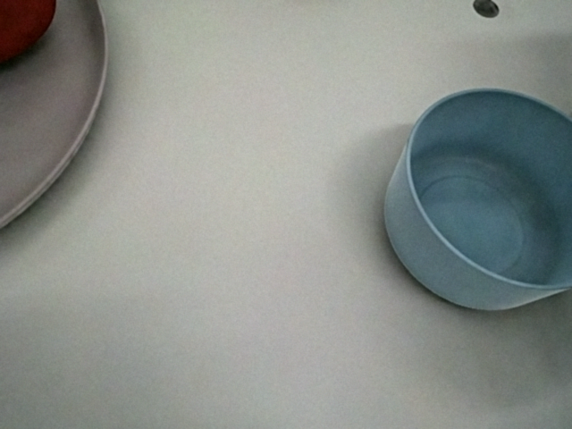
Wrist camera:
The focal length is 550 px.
(1) In this photo, does pixel (382, 188) lie less than 20 centimeters from the point the shot was taken from?
1) No
2) Yes
Solution: 1
(2) In this photo, does the blue container at (453, 196) lie less than 70 centimeters from the point the shot was taken from?
1) Yes
2) No
Solution: 1
(3) In this photo, does pixel (212, 46) lie less than 26 centimeters from the point the shot was taken from?
1) Yes
2) No
Solution: 2
(4) In this photo, does pixel (128, 291) lie less than 42 centimeters from the point the shot was taken from?
1) Yes
2) No
Solution: 1
